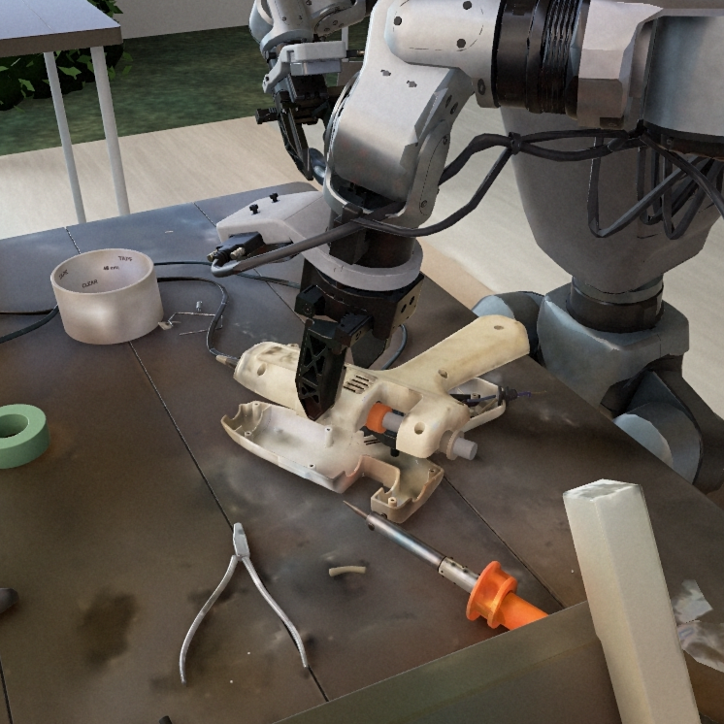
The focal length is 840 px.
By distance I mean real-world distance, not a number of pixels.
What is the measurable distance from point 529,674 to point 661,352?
561 mm

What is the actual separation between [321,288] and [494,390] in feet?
0.73

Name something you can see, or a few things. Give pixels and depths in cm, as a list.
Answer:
- green tape roll [6,450]: 57.6 cm
- orange soldering iron [507,611]: 45.3 cm
- white tape roll [99,303]: 69.6 cm

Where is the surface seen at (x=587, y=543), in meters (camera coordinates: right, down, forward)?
(0.086, 0.070, 0.322)

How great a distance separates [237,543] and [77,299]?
0.29 m

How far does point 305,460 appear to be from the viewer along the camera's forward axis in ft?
1.92

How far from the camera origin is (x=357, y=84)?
0.41 meters

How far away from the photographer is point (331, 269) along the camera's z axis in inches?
17.82

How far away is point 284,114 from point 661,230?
385mm

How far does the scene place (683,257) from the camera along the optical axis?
0.76 m

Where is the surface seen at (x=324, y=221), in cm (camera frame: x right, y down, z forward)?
(-2.1, -7.9, 47.6)

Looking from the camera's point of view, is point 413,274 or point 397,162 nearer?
point 397,162

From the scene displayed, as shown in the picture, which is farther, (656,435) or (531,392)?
(656,435)

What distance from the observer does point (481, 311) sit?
3.145ft

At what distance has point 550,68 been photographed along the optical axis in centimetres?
37.9

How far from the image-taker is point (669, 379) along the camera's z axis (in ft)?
2.67

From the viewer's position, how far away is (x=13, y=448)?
57.8cm

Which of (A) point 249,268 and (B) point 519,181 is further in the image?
(B) point 519,181
